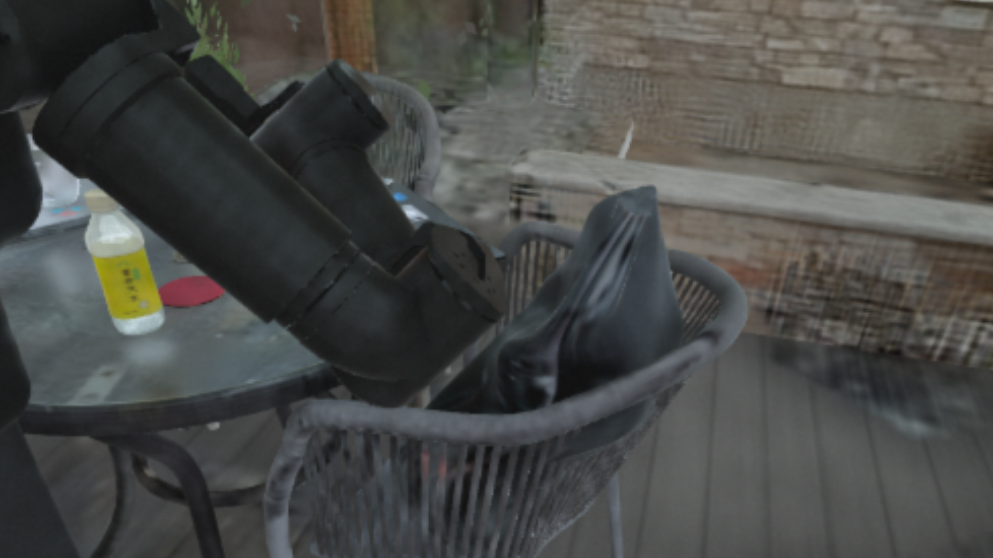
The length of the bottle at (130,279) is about 150 mm.
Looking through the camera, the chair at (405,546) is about 1054 mm away.
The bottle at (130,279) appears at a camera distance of 852 mm.
